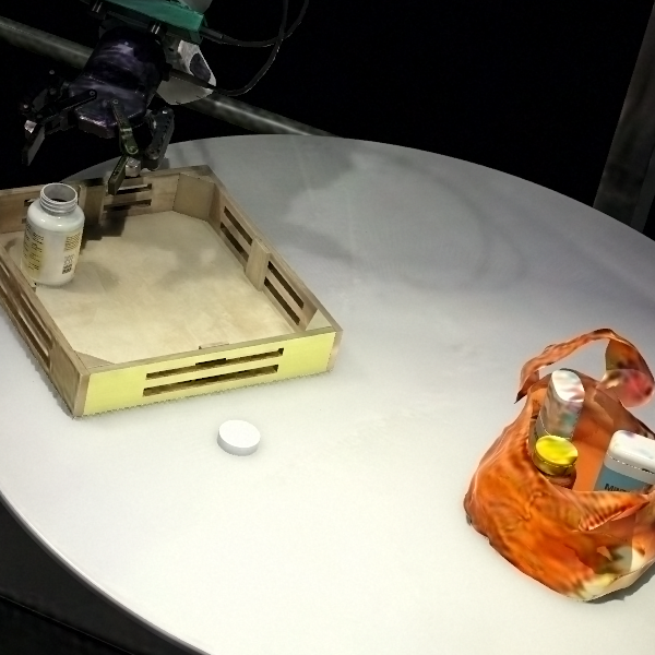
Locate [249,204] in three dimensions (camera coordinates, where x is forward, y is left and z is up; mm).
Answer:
(2298, 85, 134)

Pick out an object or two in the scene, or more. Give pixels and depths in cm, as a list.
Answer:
- white lid (240, 437): 195.7 cm
- wooden tray (174, 254): 218.7 cm
- white container (52, 266): 208.0 cm

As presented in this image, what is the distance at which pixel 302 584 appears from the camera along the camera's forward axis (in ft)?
6.005

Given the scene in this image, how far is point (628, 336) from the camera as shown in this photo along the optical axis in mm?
2243

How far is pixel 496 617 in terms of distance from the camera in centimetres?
184.7

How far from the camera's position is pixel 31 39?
284.5cm

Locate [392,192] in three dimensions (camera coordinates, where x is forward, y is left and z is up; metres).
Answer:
(2.379, -0.073, 0.152)

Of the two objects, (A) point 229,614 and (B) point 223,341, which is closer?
(A) point 229,614

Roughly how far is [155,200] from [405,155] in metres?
0.356

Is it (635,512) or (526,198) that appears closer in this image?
(635,512)

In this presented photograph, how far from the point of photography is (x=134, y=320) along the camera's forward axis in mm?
2082

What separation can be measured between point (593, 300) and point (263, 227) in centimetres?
36.5

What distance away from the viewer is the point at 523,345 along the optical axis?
2190 millimetres

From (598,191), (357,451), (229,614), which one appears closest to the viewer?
(229,614)

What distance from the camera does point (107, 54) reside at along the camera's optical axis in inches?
82.65

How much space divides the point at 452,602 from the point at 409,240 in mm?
565

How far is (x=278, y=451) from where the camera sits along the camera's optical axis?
1.969 metres

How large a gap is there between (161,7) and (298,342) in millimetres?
353
